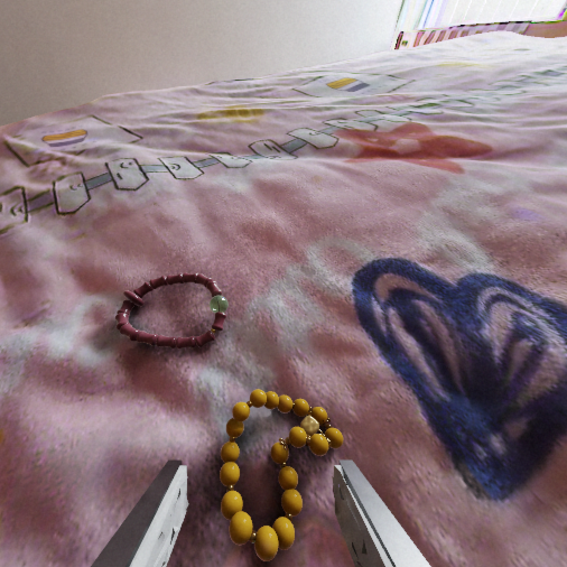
**Question:** Please determine whether the yellow bead bracelet located at (285, 528) is closer to the camera than the dark red bead bracelet located at (217, 301).
**Answer:** Yes

**Question:** Please determine whether the spot at pixel (550, 442) is closer to the camera than the spot at pixel (331, 173).
**Answer:** Yes

**Question:** Please determine whether the spot at pixel (418, 315) is closer to the camera than the spot at pixel (70, 537).
**Answer:** No

**Question:** Please determine whether the spot at pixel (238, 202) is closer to the camera than the spot at pixel (249, 482).
**Answer:** No

